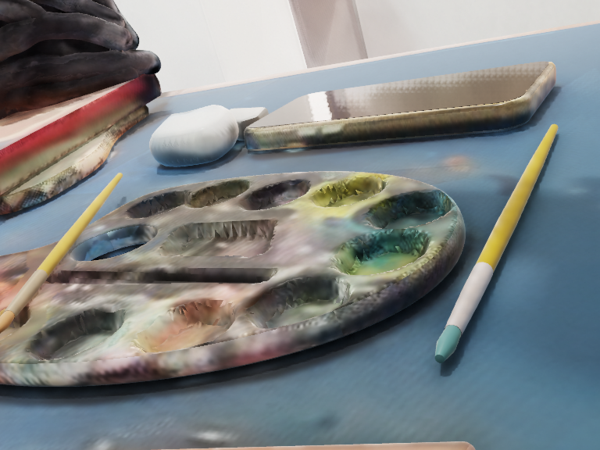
### What's the depth of the phone at (x=396, y=103) in this frame? [meters]
approximately 0.377 metres

### camera to the yellow handled paintbrush at (x=509, y=223) distance pls
[meters]
approximately 0.230 metres

### Which object lies further away from the lens, the dirty paint palette at (x=170, y=319) or the yellow brush at (x=41, y=272)?
the yellow brush

### From the camera, how far is the red edged board at (x=59, y=128)? [meters]
approximately 0.478 metres

### Guess how far the spot at pixel (x=11, y=66) is from the lens. [meters]
approximately 0.548 metres

### depth of the spot at pixel (x=595, y=366)
[meters]
approximately 0.163 metres

